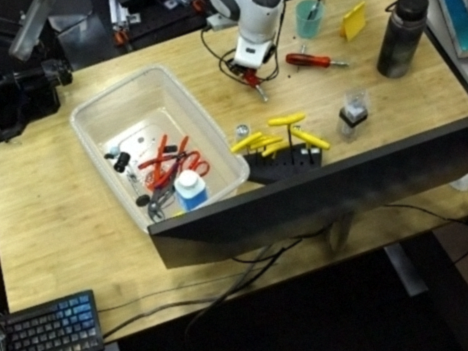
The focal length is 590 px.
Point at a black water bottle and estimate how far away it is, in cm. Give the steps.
Pixel: (398, 64)
Opposite edges: (384, 36), (417, 46)
Size in pixels = sqrt((417 - 384)**2 + (46 - 36)**2) = 34 px
Physical size ~ 8.4 cm
Depth = focal length * physical size / size in pixels = 590 * 8.4 / 34 = 145.8 cm
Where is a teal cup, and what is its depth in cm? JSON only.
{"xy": [300, 10], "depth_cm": 159.5}
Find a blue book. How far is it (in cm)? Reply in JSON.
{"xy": [454, 5], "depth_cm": 158.0}
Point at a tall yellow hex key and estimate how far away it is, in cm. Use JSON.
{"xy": [294, 118], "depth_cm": 123.8}
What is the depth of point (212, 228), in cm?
91.2
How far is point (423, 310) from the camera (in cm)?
200.8
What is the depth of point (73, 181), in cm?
149.5
